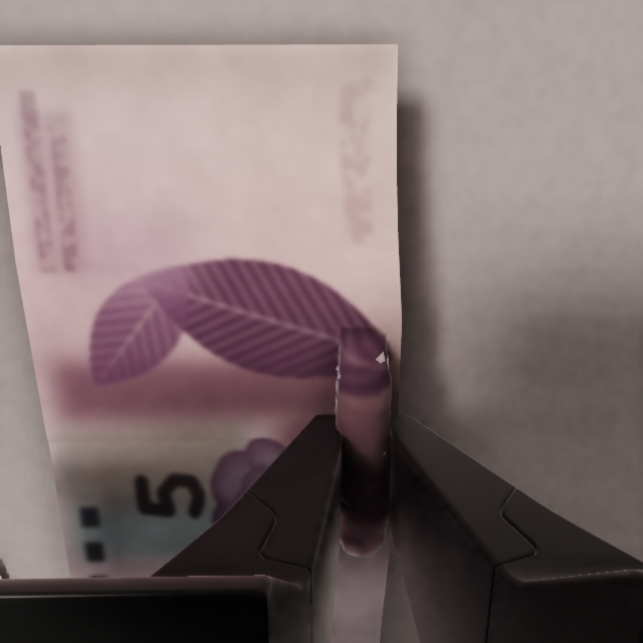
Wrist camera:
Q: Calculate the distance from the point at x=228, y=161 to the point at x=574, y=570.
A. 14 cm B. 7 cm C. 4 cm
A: B
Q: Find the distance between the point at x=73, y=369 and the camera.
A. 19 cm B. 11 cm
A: B
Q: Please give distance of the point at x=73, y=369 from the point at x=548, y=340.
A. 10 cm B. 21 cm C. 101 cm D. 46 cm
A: A
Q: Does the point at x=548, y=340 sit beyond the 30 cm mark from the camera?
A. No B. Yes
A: A
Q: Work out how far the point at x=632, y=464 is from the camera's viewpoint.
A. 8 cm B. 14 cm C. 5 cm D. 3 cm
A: B
